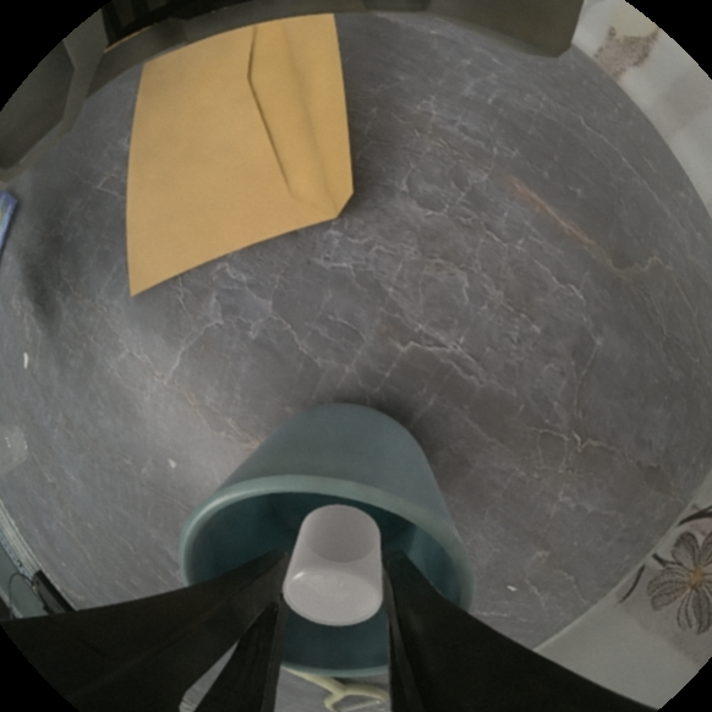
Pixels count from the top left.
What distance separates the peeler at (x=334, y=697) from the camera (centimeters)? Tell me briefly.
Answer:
The peeler at (x=334, y=697) lies at roughly 13.0 cm from the camera.
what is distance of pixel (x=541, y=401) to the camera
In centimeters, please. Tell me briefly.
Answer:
Pixel (x=541, y=401) is at a depth of 12.3 cm.
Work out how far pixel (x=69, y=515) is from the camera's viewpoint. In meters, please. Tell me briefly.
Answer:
Measured from the camera, pixel (x=69, y=515) is 0.143 m away.
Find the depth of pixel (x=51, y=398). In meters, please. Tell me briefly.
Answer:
Along the camera's viewing axis, pixel (x=51, y=398) is 0.137 m out.
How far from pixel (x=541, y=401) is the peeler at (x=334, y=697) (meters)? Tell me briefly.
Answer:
A straight line from the peeler at (x=334, y=697) to pixel (x=541, y=401) would be 0.262 m long.
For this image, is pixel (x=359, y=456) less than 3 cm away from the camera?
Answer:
No.
